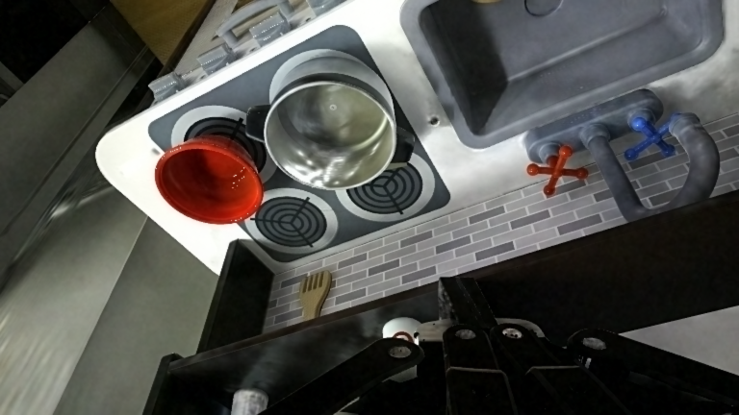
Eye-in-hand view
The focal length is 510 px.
Give me the direct distance from the blue tap handle @ x=654, y=135 to the faucet @ x=697, y=154. (Unit: centimeters) 9.3
What's the camera depth reading for the blue tap handle @ x=654, y=135 in centimeters? 46.6
Quick one: depth of the cooking pot @ x=308, y=130 in centimeters? 53.9
Is the wooden spatula @ x=314, y=304 nearer the camera than the faucet @ x=697, y=154, or is it the reverse? faucet
Give me the range from the camera to the red bowl @ x=196, y=169. (Unit: centimeters) 57.4
Compute the depth of the cross-shaped tap handle @ x=558, y=163 in camera coordinates. (Unit: centimeters) 49.4
what depth is the spot at x=382, y=116 at
(Unit: centimeters) 52.6
